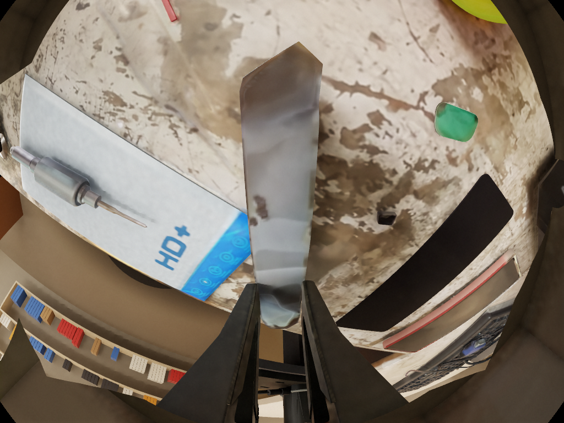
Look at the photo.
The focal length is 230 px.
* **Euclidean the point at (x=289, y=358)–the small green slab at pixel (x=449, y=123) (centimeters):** 35.7
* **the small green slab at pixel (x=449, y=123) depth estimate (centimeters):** 8.7
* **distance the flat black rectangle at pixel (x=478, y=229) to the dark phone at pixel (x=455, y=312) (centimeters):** 11.9
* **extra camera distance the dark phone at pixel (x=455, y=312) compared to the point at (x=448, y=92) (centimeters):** 10.5
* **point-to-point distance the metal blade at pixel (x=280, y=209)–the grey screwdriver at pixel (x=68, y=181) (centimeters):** 11.1
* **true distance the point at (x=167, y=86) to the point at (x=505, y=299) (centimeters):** 44.3
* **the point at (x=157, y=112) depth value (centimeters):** 8.6
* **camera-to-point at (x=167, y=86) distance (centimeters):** 8.0
